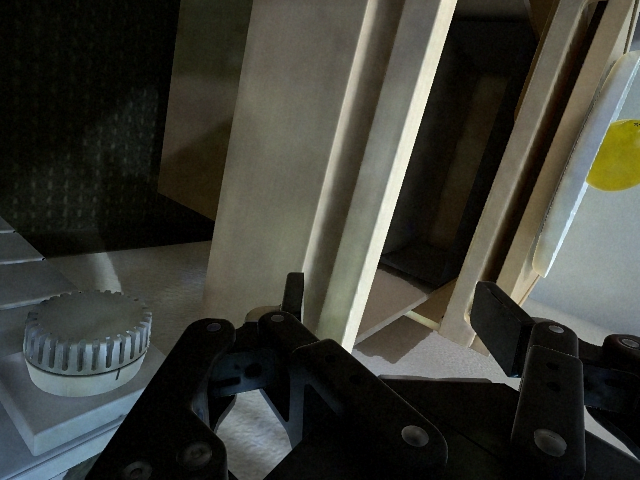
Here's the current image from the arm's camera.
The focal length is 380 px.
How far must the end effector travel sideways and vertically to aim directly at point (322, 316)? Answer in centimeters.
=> Left 2.9 cm, then down 5.0 cm.
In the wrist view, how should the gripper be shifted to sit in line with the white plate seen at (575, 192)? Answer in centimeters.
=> Right 20.4 cm, then up 0.8 cm.
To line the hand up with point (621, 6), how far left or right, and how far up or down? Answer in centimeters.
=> Right 23.5 cm, then up 16.7 cm.
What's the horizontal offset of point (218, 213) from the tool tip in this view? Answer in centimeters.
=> Left 11.1 cm.
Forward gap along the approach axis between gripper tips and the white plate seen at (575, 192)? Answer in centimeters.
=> 18.9 cm.
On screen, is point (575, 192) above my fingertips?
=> Yes.
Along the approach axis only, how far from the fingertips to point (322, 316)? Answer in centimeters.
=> 6.2 cm.
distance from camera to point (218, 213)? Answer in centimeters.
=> 29.7 cm.
